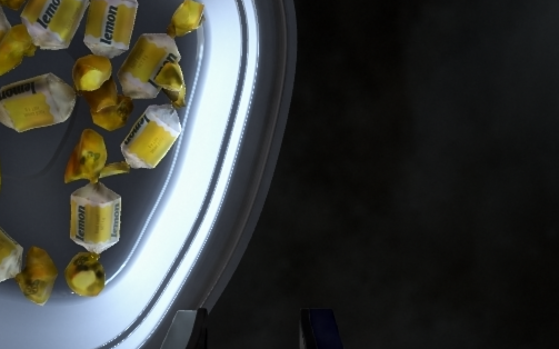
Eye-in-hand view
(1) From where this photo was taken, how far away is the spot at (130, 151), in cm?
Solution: around 25.1 cm
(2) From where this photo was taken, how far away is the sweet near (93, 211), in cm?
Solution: around 25.4 cm
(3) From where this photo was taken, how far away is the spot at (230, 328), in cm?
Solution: around 28.8 cm
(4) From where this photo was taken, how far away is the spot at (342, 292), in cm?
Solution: around 29.4 cm
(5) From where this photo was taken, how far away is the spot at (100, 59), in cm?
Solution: around 24.7 cm
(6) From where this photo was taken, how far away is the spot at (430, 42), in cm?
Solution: around 28.2 cm
